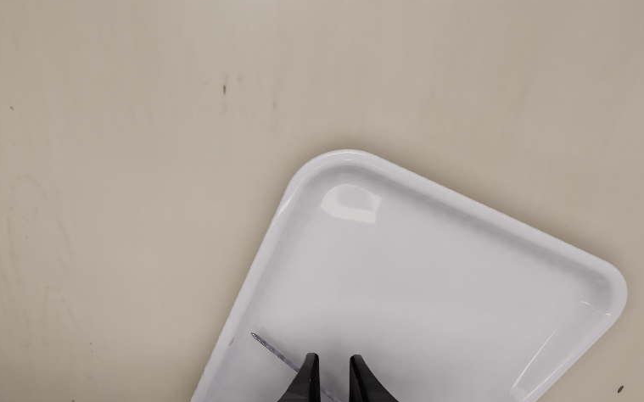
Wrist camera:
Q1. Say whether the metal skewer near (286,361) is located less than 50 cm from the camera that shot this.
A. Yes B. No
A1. A.

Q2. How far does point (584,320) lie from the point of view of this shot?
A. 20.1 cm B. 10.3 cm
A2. A.

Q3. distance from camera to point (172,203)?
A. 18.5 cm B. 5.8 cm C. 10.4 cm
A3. A.

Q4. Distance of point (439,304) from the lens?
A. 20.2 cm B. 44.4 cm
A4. A.

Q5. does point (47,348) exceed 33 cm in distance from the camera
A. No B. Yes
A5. A.

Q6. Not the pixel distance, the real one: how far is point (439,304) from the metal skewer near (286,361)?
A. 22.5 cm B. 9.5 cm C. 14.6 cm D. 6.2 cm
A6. B.

